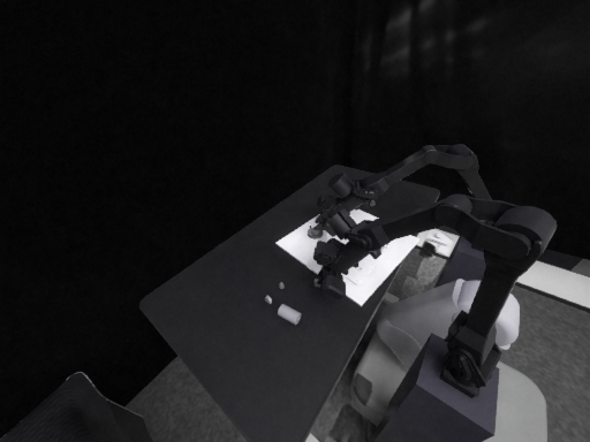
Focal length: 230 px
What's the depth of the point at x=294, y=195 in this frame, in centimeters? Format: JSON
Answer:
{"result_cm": 116.8}
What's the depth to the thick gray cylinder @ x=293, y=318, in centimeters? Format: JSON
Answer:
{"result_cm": 61.1}
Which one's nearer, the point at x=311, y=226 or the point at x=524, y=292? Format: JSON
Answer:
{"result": "point at x=311, y=226"}
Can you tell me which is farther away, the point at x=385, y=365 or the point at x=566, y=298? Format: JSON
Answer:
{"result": "point at x=566, y=298"}
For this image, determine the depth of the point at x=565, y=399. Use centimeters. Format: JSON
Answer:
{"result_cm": 108.0}
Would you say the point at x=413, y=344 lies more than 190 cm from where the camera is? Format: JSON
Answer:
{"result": false}
